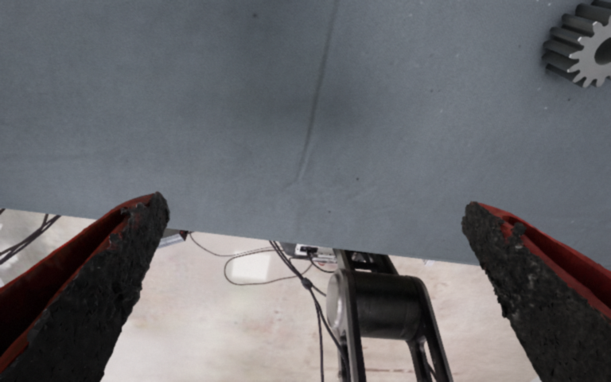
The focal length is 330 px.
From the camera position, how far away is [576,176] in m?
0.263

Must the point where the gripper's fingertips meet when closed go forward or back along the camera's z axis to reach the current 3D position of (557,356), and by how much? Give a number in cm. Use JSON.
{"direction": "back", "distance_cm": 3.8}

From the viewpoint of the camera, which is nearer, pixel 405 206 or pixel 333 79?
pixel 333 79

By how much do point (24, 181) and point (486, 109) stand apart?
1.128 feet

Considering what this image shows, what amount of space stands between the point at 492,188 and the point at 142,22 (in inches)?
10.86

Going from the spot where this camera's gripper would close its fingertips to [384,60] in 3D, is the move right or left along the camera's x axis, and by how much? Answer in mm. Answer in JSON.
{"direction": "right", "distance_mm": 45}

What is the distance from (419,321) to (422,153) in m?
0.466

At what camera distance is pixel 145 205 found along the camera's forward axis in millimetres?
84

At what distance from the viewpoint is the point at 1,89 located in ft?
0.678

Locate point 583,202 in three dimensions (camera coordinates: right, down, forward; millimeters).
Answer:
(239, 10, 281)

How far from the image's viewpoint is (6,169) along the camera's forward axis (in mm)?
242

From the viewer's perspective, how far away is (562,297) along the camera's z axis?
6.0 centimetres

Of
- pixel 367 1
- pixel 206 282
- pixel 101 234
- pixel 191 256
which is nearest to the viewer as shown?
pixel 101 234

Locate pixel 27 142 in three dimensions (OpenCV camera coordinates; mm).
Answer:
(-195, -34, 230)

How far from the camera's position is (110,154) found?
0.238 m

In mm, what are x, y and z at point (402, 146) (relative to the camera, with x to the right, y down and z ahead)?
(71, -33, 242)

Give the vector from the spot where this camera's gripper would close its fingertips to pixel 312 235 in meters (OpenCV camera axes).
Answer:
(0.002, 0.031, 0.195)

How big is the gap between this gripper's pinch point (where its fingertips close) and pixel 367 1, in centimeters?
14.5

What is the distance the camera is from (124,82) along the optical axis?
0.678 feet

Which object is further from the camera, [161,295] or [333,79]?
[161,295]

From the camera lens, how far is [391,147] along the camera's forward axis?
24.2 centimetres

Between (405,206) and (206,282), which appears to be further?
(206,282)

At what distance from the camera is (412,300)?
0.612m

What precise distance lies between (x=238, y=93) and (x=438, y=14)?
0.423 ft

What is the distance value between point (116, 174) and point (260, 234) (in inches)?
4.85

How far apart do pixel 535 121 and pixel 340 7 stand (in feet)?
0.527

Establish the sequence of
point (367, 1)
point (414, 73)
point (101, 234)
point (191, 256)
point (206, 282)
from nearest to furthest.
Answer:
point (101, 234) < point (367, 1) < point (414, 73) < point (191, 256) < point (206, 282)
